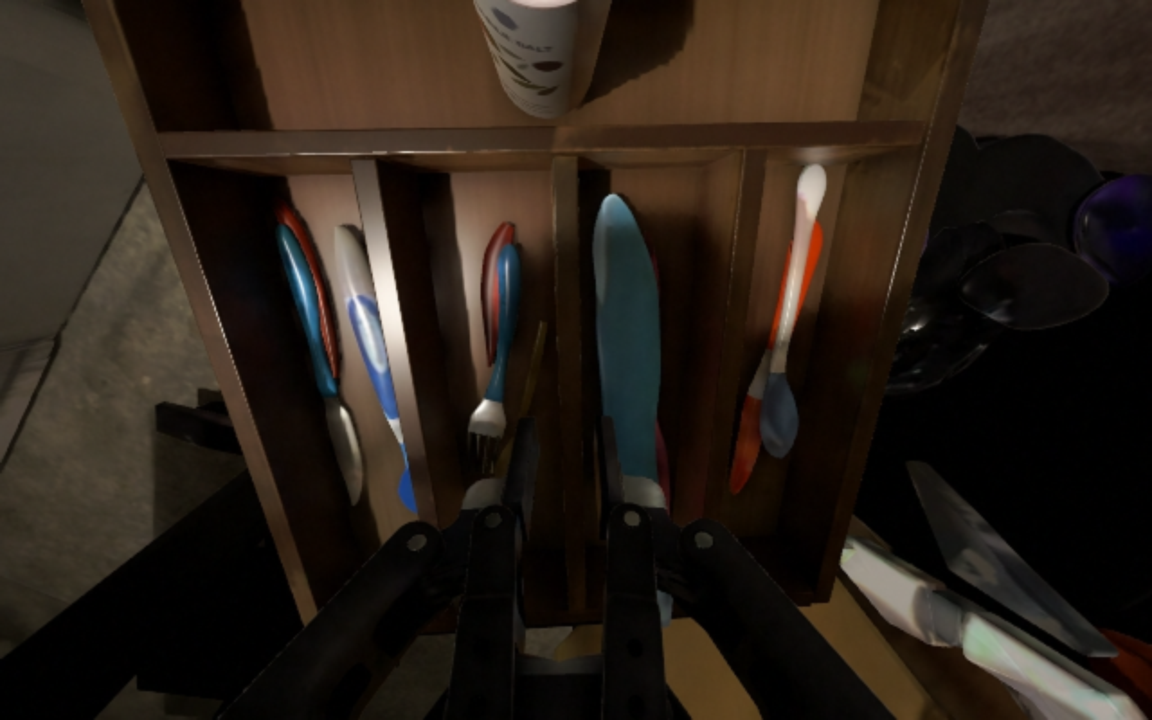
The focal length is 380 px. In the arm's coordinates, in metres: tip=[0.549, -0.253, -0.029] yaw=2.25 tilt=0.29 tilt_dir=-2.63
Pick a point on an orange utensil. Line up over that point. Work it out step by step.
Orange utensil: at (746, 454)
Going straight down, the gripper lands at: (565, 408)
Error right in the picture ~ 0.100 m
Error up in the picture ~ -0.041 m
Picture right, in the arm's axes = (cos(yaw), sin(yaw)) = (cos(2.25), sin(2.25)) = (-0.628, 0.778)
Picture up, in the arm's axes = (-sin(yaw), cos(yaw)) = (-0.778, -0.628)
Move = error right * picture right + error up * picture up = 0.100 * (-0.628, 0.778) + (-0.041) * (-0.778, -0.628) = (-0.031, 0.104) m
Goal = tip + move = (0.549, -0.253) + (-0.031, 0.104) = (0.518, -0.149) m
Distance to move = sqrt((-0.031)**2 + 0.104**2) = 0.109 m
Lined up before the move (within 0.02 m)? 0.109 >= 0.02, so no
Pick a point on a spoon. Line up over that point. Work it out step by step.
Spoon: at (783, 429)
Going straight down, the gripper lands at: (565, 408)
Error right in the picture ~ 0.116 m
Error up in the picture ~ -0.025 m
Picture right, in the arm's axes = (cos(yaw), sin(yaw)) = (cos(2.25), sin(2.25)) = (-0.628, 0.778)
Picture up, in the arm's axes = (-sin(yaw), cos(yaw)) = (-0.778, -0.628)
Move = error right * picture right + error up * picture up = 0.116 * (-0.628, 0.778) + (-0.025) * (-0.778, -0.628) = (-0.053, 0.106) m
Goal = tip + move = (0.549, -0.253) + (-0.053, 0.106) = (0.496, -0.147) m
Distance to move = sqrt((-0.053)**2 + 0.106**2) = 0.119 m
Lined up before the move (within 0.02 m)? 0.119 >= 0.02, so no
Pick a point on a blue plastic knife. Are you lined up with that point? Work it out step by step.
Blue plastic knife: at (630, 308)
Going straight down, the gripper lands at: (565, 408)
Error right in the picture ~ 0.031 m
Error up in the picture ~ 0.040 m
Picture right, in the arm's axes = (cos(yaw), sin(yaw)) = (cos(2.25), sin(2.25)) = (-0.628, 0.778)
Picture up, in the arm's axes = (-sin(yaw), cos(yaw)) = (-0.778, -0.628)
Move = error right * picture right + error up * picture up = 0.031 * (-0.628, 0.778) + 0.040 * (-0.778, -0.628) = (-0.051, -0.001) m
Goal = tip + move = (0.549, -0.253) + (-0.051, -0.001) = (0.498, -0.254) m
Distance to move = sqrt((-0.051)**2 + (-0.001)**2) = 0.051 m
Lined up (within 0.02 m)? 0.051 >= 0.02, so no
